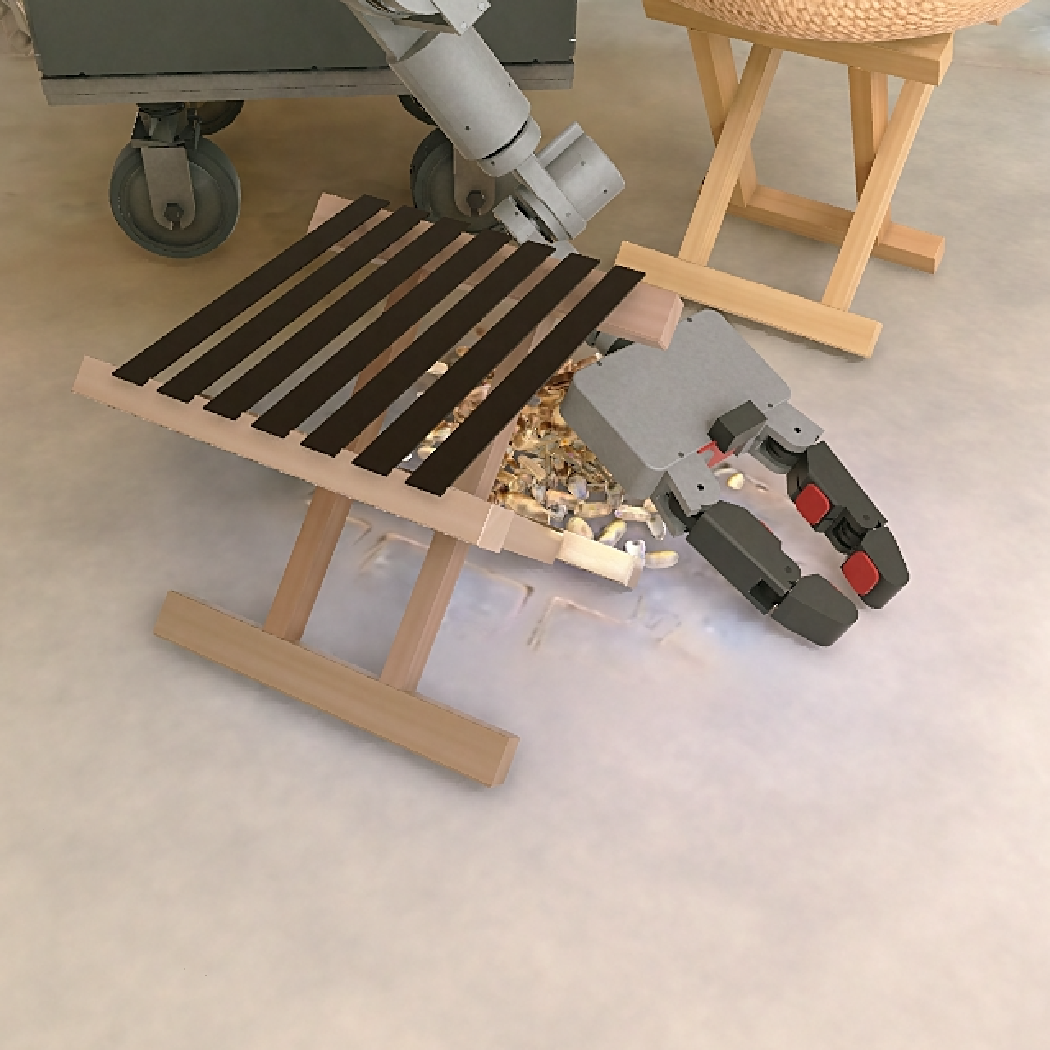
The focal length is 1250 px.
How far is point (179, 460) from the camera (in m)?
1.16
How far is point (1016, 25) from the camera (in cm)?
209.6
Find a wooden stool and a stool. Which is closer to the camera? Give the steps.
Wooden stool: at (338, 476), depth ≈ 73.1 cm
Stool: at (719, 74), depth ≈ 128.8 cm
Depths: 73.1 < 128.8
Closer: wooden stool
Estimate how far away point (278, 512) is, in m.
1.11
